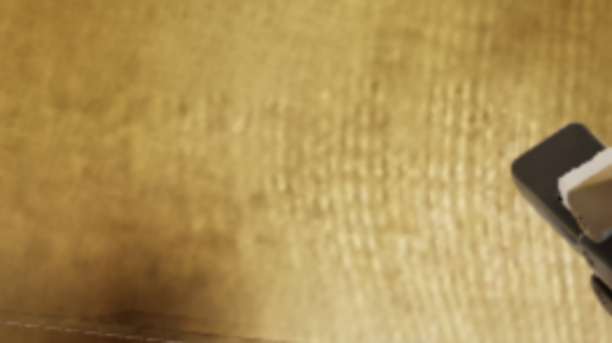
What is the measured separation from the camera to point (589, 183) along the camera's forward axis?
2.161 ft

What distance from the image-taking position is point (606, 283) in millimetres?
692

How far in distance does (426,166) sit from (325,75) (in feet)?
0.12

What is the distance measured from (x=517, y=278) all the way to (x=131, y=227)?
10.4 centimetres

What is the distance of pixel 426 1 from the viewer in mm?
790

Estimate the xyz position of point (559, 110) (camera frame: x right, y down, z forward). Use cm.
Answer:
(6.7, -1.6, 77.9)

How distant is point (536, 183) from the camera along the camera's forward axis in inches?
28.31

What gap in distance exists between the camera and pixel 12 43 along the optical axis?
2.627 ft

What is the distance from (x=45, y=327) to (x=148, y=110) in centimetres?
6.5

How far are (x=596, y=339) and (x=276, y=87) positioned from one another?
109 millimetres

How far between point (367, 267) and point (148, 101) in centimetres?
7.5

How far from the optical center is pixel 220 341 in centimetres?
78.5

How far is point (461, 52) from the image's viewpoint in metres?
0.79

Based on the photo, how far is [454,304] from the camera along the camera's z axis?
776 millimetres

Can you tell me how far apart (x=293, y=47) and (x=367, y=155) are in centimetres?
3.6

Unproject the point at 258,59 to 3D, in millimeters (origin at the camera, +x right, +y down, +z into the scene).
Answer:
(-13, -30, 790)

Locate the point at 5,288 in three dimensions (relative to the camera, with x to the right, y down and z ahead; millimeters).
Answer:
(-81, 31, 789)

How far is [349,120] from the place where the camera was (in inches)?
30.86
